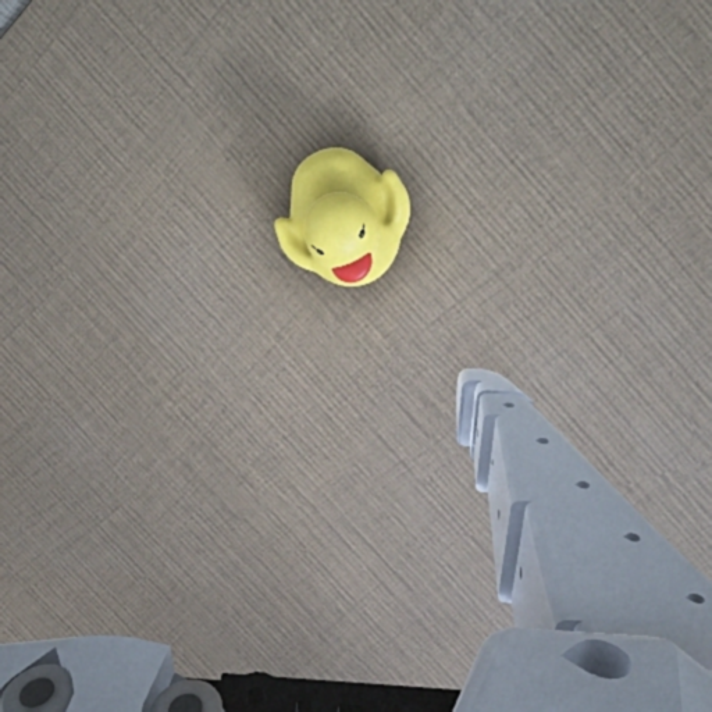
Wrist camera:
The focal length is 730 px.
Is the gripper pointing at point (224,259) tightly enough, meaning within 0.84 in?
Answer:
no
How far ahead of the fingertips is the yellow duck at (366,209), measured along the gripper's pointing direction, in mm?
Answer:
57 mm
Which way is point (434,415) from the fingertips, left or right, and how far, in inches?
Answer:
right 0.5 in
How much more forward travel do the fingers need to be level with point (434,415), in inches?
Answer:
2.4 in
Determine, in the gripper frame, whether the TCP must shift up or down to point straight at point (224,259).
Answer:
down
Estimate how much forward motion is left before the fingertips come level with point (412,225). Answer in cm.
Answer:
7.7 cm
